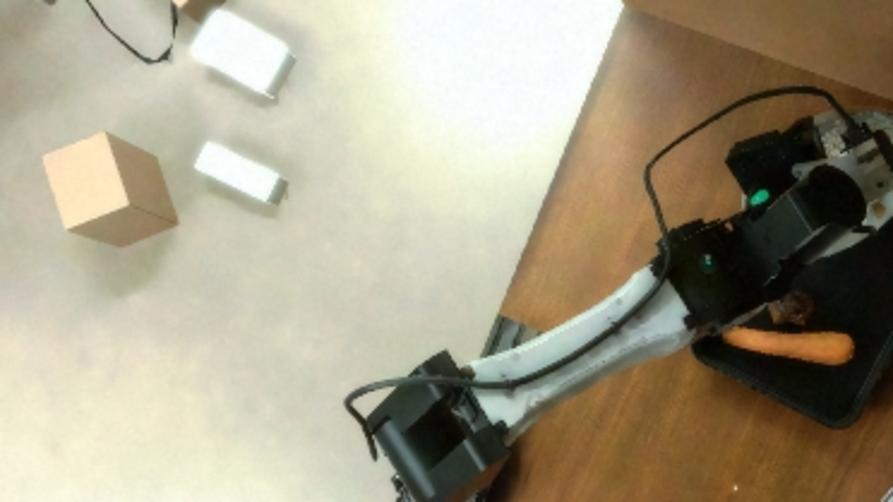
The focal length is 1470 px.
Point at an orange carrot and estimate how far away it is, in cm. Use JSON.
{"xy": [831, 351], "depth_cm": 144.6}
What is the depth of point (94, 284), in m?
2.399
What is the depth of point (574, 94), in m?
2.291
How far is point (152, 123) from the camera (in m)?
2.396
